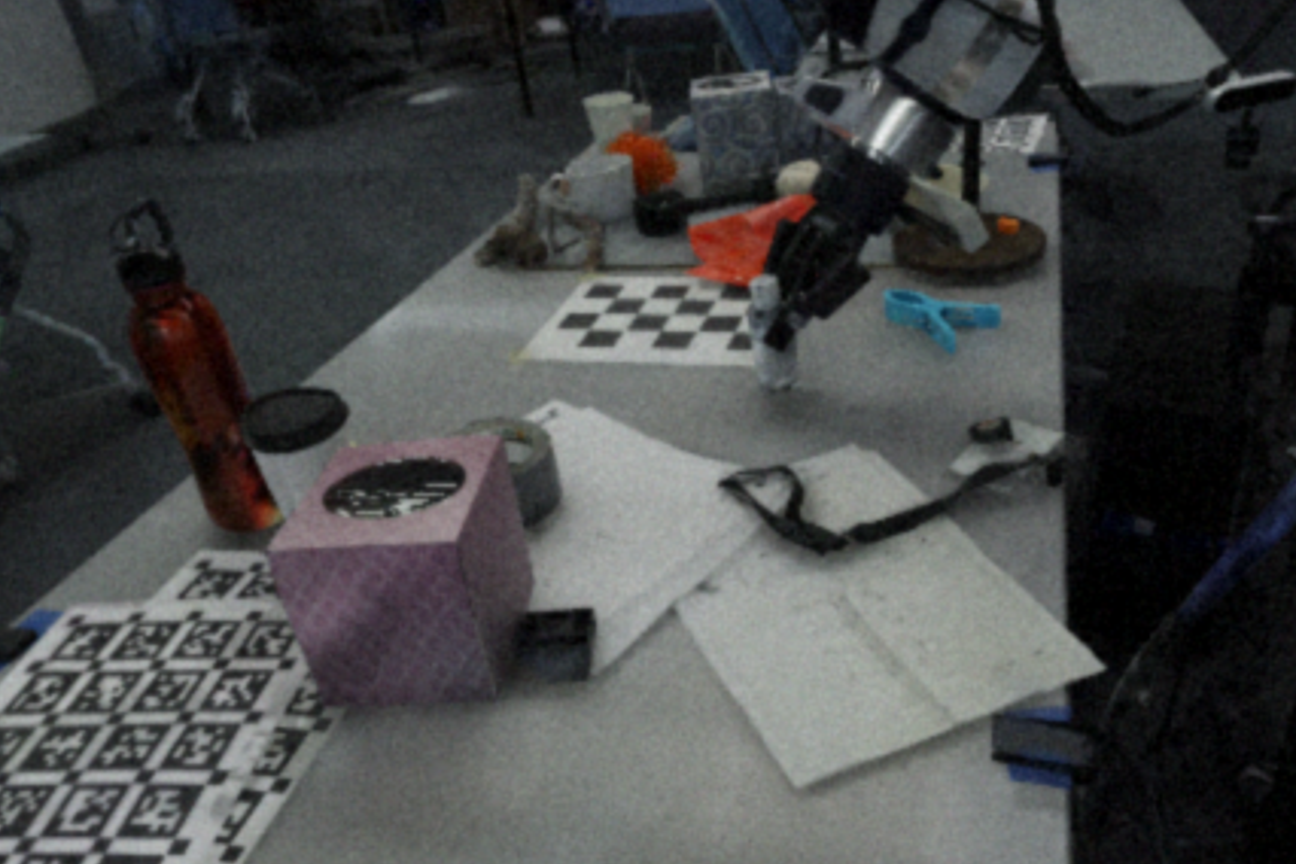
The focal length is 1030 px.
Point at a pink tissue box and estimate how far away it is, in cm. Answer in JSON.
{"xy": [375, 622], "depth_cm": 61.9}
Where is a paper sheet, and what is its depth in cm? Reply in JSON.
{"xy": [975, 646], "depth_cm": 64.3}
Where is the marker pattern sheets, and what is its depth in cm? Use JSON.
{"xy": [44, 822], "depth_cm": 60.0}
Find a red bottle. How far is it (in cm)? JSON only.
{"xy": [165, 342], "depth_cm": 75.6}
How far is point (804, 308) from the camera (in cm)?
86.2
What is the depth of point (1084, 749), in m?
0.562
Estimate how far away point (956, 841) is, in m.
0.532
